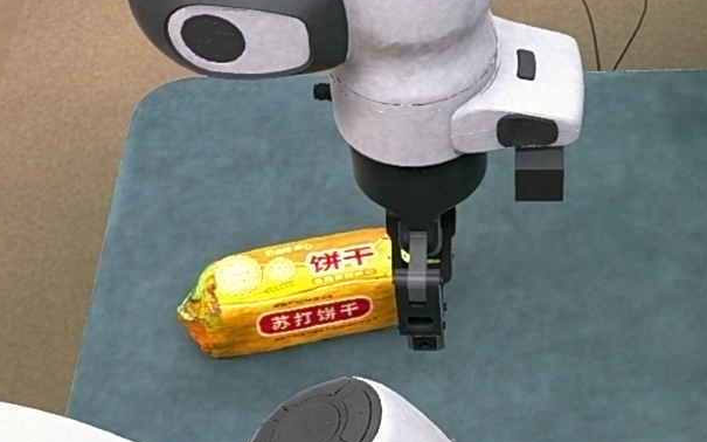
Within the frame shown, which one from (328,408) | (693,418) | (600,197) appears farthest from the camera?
(600,197)

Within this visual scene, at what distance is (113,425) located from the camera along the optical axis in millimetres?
1164

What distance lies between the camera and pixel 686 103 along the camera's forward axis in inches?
52.13

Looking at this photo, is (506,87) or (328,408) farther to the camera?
(506,87)

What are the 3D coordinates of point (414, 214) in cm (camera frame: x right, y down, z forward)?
(3.3, -0.3, 89.3)

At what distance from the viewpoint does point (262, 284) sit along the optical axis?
116.4cm

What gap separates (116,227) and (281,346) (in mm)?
186

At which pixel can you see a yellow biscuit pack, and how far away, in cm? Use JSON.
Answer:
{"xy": [342, 299], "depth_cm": 116.3}

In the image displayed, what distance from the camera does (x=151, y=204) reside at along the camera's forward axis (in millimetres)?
1299

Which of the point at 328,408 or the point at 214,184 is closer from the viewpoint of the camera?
the point at 328,408

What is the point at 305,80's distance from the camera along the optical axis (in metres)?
1.376

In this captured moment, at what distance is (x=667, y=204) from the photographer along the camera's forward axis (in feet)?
4.129

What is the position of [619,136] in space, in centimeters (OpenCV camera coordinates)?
(20.9, -6.7, 130.7)

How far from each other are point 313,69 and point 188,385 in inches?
17.38

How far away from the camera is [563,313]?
119.9 cm

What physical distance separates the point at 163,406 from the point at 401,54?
18.08 inches

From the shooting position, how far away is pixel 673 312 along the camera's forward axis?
1.192 metres

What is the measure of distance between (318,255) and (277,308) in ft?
0.164
